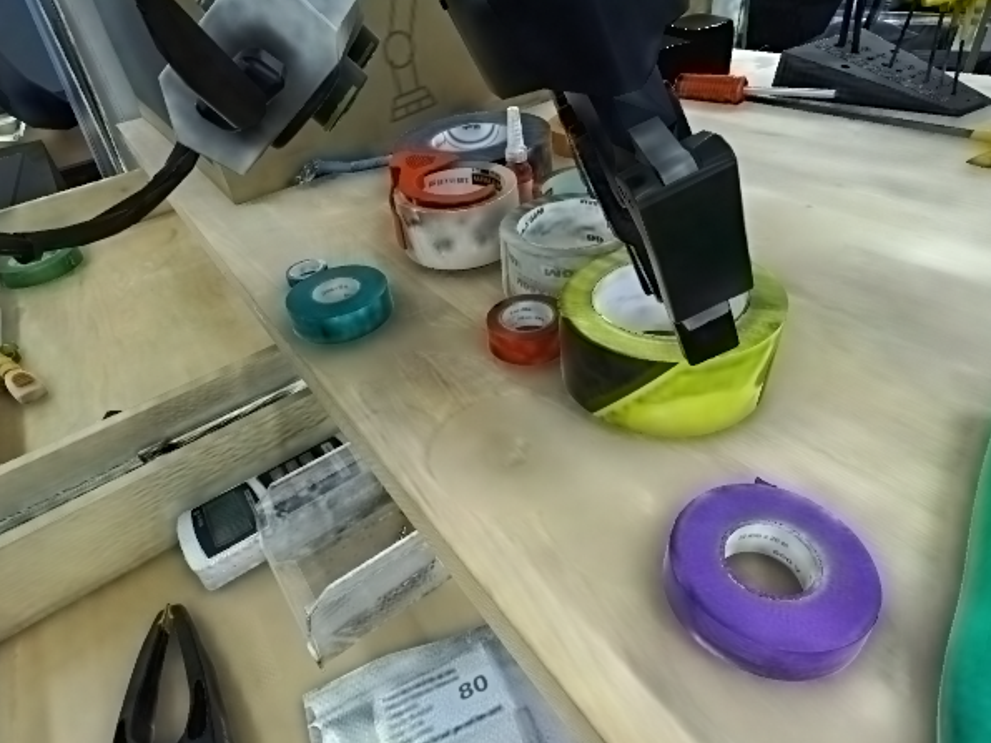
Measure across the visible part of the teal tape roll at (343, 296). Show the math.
Real size ≈ 7.0 cm
Edge pixels: (291, 321), (388, 288)
Size in the image = √((388 − 291)² + (321 − 288)²) = 102 px
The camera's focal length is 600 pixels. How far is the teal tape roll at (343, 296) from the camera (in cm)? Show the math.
Depth = focal length × real size ÷ size in the image = 600 × 7.0 ÷ 102 = 41.2 cm
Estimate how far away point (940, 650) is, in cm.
21.0
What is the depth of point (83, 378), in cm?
68.6
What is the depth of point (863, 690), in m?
0.203
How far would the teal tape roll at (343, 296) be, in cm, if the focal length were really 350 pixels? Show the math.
Depth = focal length × real size ÷ size in the image = 350 × 7.0 ÷ 102 = 24.0 cm
